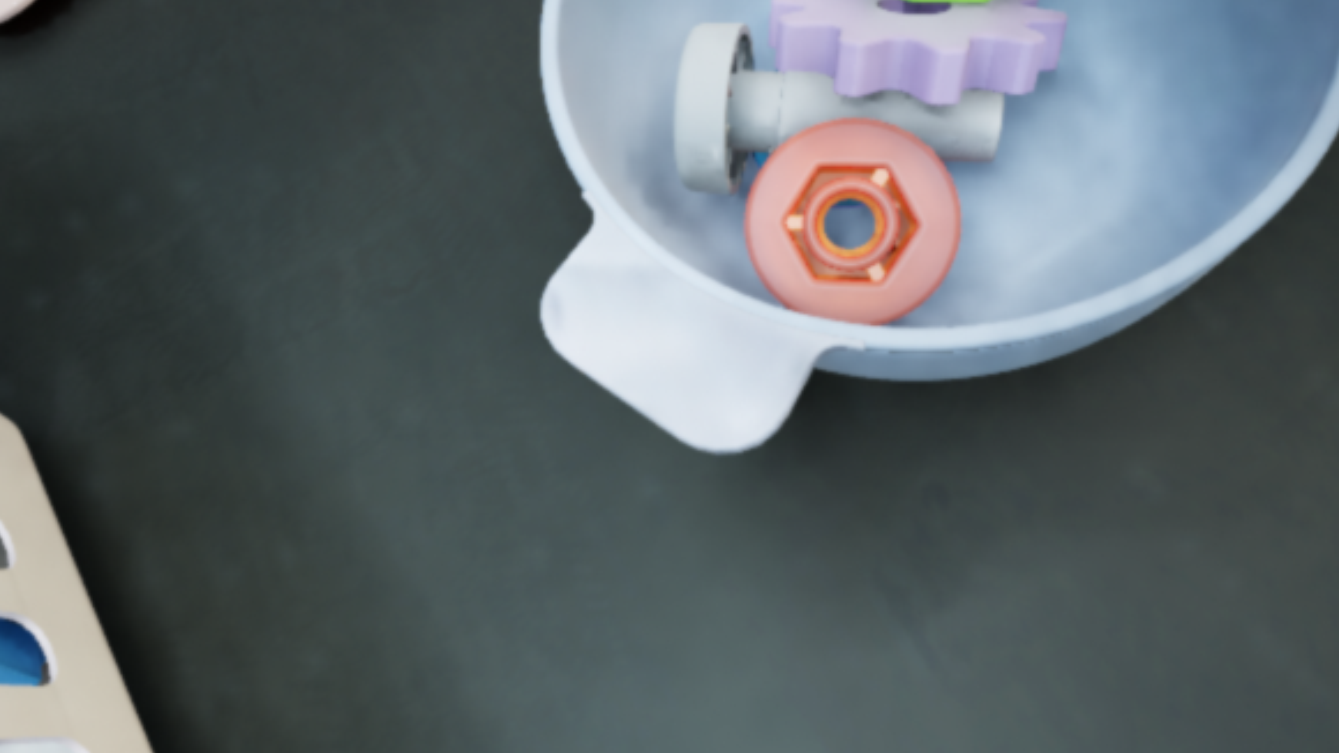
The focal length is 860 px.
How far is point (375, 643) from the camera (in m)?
0.168
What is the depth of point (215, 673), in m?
0.173
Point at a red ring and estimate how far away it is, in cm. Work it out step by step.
Pixel: (908, 179)
Endpoints: (745, 221), (960, 221)
Apparent size = 960 - 745 = 215 px
Physical size ≈ 3.6 cm
Depth = focal length · physical size / apparent size = 860 · 3.6 / 215 = 14.4 cm
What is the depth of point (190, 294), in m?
0.209
